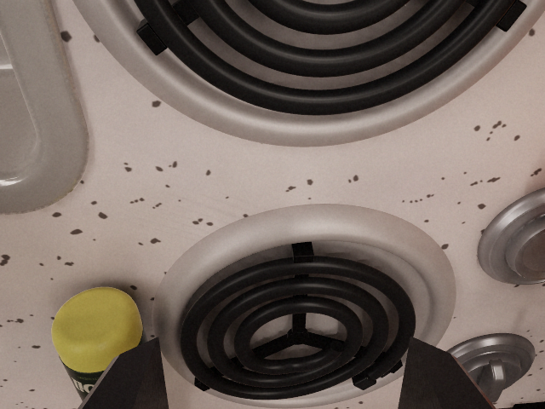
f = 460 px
Question: Move the end effector until it points at the surface at (398, 95) — how far in each direction, sideways and vertical?
Answer: Right by 1 inch; up by 2 inches.

Question: fingertips to the surface at (433, 218), forward component along the gripper's axis only?
Answer: 3 inches.

Question: Question for the scene: gripper goes 1 inch ahead in its facing direction — is the surface at (324, 269) still beyond it?
Answer: Yes.

Question: How far must the end effector move forward until its tips are level with the surface at (398, 95)?
Answer: 2 inches.

Question: Checking alignment with the surface at (324, 269): does the arm go left or right?
Answer: Right.

